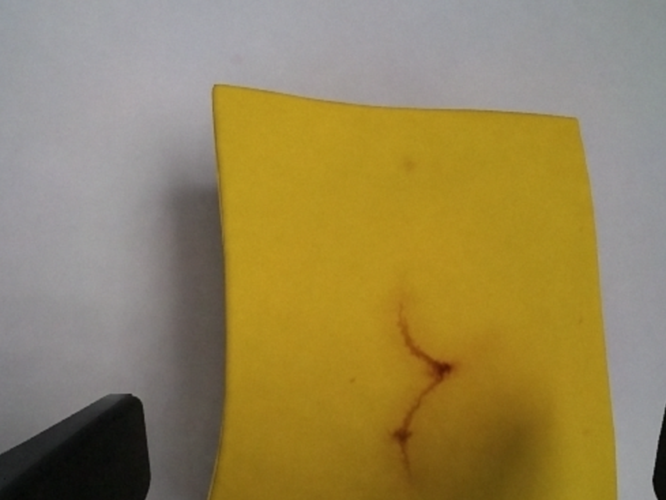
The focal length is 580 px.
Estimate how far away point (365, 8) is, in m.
0.228
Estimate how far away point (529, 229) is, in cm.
15.4
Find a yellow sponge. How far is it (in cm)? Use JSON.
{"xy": [383, 424], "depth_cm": 13.7}
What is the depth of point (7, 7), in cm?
20.3
